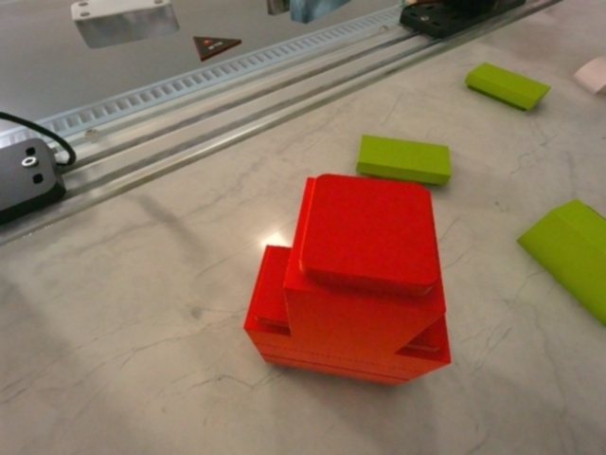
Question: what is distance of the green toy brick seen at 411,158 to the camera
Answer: about 198 mm

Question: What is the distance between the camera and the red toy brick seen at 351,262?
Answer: about 53 mm

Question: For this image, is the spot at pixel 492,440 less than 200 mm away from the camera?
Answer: yes

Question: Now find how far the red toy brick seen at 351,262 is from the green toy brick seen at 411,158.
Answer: about 169 mm

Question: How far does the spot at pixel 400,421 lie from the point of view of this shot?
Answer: about 122 mm

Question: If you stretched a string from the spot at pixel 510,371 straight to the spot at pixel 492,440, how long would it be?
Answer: about 32 mm

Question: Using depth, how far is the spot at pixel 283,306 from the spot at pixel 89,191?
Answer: about 195 mm

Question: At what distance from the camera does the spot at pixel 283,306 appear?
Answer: about 87 mm

